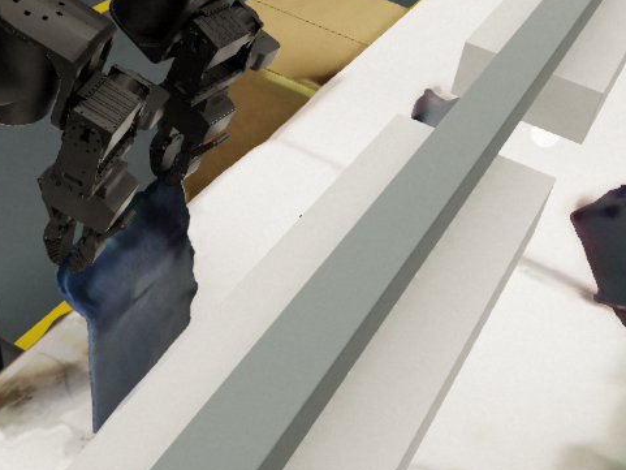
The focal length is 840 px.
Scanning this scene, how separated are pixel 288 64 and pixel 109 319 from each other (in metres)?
1.264

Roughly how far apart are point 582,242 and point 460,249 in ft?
3.761

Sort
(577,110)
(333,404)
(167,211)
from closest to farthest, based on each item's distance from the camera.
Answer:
(333,404) < (577,110) < (167,211)

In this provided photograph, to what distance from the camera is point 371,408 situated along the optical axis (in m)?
0.437

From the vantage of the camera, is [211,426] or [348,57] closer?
[211,426]

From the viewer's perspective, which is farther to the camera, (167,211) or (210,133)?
(167,211)

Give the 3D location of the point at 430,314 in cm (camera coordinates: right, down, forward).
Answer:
(6.9, 4.6, 49.3)

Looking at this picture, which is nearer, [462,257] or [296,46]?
[462,257]

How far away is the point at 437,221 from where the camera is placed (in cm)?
50.6

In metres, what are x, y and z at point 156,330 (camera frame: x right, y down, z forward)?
(-0.216, 0.131, 1.166)

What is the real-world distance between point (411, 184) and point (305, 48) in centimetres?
177.5

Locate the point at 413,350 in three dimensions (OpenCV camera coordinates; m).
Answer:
(0.056, 0.065, 0.470)

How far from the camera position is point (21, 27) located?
0.698 meters

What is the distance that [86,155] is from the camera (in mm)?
764

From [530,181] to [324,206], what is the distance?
160 millimetres

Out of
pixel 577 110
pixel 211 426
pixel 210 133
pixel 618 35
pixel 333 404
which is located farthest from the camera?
pixel 210 133

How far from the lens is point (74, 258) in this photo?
932 mm

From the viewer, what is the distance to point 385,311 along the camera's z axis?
0.474 m

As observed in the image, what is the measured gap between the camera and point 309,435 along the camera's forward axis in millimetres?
419

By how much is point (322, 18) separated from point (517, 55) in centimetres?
177.5

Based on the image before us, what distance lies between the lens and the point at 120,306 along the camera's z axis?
104.5 centimetres

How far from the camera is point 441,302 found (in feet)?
1.646

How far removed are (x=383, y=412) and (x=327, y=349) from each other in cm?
5.3
